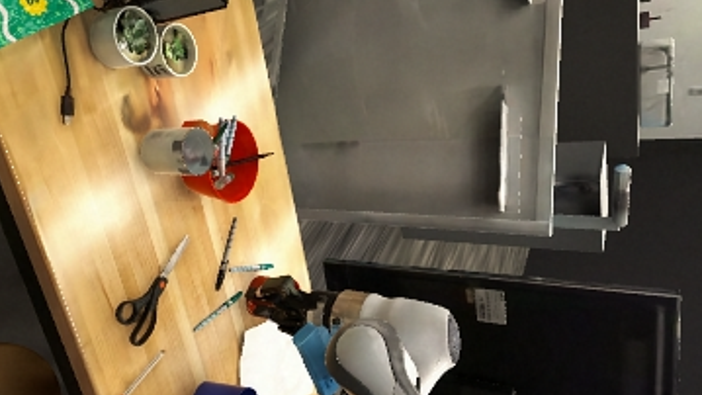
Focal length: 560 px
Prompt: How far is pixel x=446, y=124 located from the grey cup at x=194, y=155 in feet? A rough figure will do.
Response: ~4 feet

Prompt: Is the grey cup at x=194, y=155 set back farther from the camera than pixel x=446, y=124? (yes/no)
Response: No

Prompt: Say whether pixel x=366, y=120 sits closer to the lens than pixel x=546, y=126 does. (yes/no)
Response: No

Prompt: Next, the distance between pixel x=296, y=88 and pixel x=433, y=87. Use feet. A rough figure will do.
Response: It comes to 2 feet.

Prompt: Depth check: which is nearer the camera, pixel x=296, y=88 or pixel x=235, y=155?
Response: Pixel x=235, y=155, I think.

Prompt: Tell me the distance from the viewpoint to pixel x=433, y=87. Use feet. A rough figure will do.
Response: Approximately 7 feet.

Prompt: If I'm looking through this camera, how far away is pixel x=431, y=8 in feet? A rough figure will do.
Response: 7 feet, roughly.

